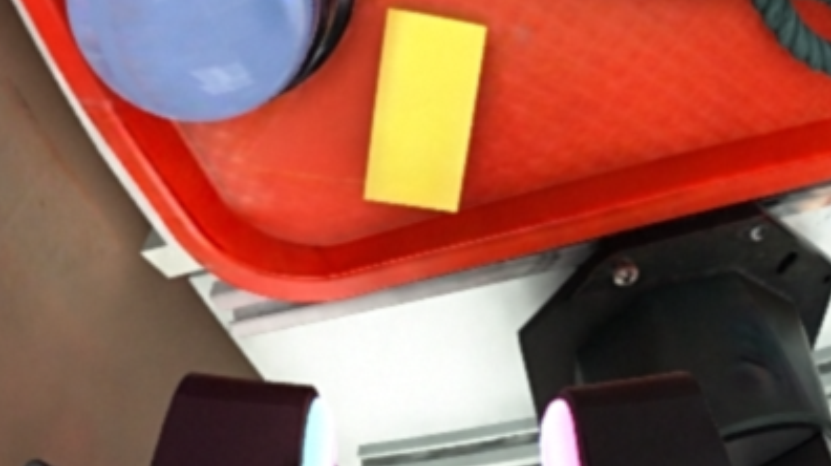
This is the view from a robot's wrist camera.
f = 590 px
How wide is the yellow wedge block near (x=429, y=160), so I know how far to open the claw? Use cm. ~3.0 centimeters
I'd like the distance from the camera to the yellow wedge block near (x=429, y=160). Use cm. ~18.7 centimeters
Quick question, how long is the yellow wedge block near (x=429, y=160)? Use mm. ~61 millimeters
